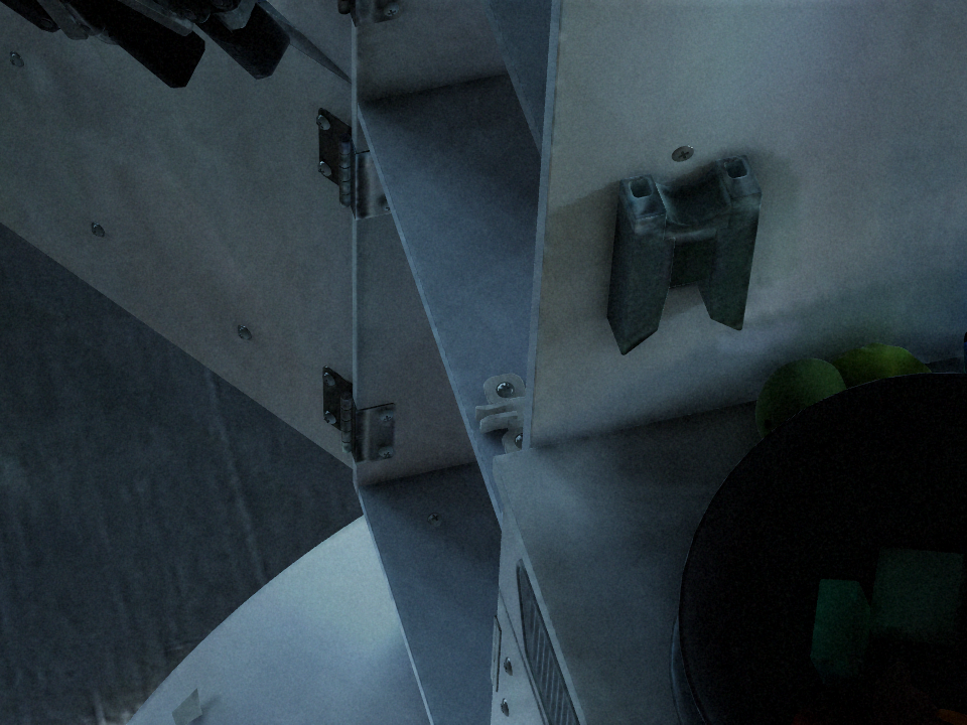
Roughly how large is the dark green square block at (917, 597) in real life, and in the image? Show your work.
Physical span ≈ 3.2 cm
Edges: (913, 641), (923, 549)
Span in the image = sqrt((923 - 913)^2 + (641 - 549)^2) = 93 px
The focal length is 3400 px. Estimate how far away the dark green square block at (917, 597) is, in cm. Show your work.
Depth = focal length * physical span / span in the image = 3400 * 3.2 / 93 = 117.0 cm
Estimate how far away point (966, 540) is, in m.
1.213
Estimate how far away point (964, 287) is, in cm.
122.4
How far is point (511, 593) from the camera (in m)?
1.282
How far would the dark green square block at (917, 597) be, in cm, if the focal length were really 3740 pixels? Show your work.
Depth = focal length * physical span / span in the image = 3740 * 3.2 / 93 = 128.7 cm
